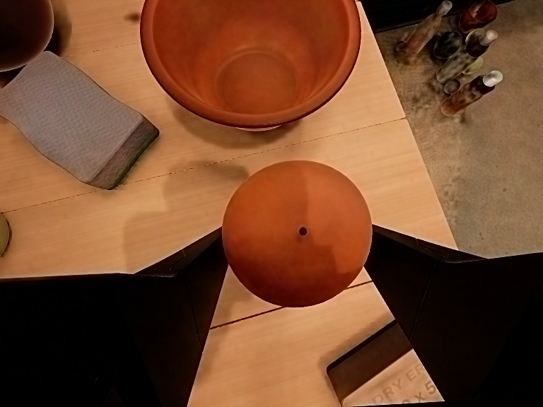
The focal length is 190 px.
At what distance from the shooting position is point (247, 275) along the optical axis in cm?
7.2

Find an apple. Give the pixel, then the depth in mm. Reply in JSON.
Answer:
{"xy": [308, 225], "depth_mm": 71}

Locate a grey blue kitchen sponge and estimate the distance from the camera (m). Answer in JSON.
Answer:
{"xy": [45, 93], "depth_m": 0.158}

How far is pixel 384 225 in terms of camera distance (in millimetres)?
182

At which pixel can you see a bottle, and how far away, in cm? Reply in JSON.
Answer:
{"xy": [466, 59], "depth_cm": 62.3}

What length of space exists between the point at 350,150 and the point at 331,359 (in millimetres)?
196

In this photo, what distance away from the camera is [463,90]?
0.611 m

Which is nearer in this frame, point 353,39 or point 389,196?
point 353,39

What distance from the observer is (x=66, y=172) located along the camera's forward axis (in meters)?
0.180

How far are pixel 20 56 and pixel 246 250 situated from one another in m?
0.281

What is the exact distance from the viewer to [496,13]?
2.287ft

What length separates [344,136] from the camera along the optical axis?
19.4 centimetres

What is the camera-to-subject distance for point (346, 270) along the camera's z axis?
0.068 meters

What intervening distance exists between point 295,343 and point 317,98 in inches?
7.86

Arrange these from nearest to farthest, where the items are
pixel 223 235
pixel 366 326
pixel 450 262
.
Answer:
pixel 450 262 → pixel 223 235 → pixel 366 326

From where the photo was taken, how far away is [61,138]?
15.4cm

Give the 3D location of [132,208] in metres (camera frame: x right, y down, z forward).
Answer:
(-0.132, 0.005, 0.177)

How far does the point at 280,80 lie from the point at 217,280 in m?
0.199

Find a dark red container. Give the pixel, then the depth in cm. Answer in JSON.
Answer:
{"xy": [488, 13], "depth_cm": 71.9}

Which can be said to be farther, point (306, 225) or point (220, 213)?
point (220, 213)

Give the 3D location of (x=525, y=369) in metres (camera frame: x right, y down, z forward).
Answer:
(0.058, 0.038, 0.043)
